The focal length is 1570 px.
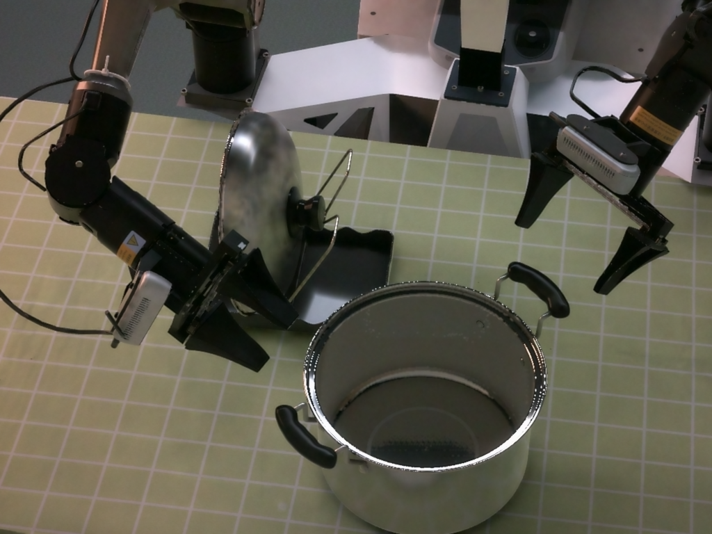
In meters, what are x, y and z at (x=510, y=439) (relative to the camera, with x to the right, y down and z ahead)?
(0.138, 0.154, 1.407)

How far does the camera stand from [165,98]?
3.032 m

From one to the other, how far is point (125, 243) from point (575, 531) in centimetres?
50.0

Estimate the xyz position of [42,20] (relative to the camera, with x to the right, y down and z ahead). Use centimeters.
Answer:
(-64.0, -50.3, 319.9)

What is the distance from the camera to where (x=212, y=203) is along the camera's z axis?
1.783 metres

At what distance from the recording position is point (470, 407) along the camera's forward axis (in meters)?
1.581

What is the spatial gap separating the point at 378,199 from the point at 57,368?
0.413m

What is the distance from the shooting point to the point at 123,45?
4.738 feet

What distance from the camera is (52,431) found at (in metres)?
1.571

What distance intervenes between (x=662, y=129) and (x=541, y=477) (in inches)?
14.12

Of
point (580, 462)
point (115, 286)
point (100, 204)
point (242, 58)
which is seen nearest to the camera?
point (100, 204)

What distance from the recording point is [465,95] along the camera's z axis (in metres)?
1.878

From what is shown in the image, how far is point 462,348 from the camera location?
1.572m

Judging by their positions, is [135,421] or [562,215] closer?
[135,421]

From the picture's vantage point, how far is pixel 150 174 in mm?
1817

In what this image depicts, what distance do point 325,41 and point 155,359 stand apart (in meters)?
1.612

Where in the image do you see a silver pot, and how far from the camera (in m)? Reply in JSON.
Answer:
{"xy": [416, 379], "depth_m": 1.605}

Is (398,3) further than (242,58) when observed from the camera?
Yes
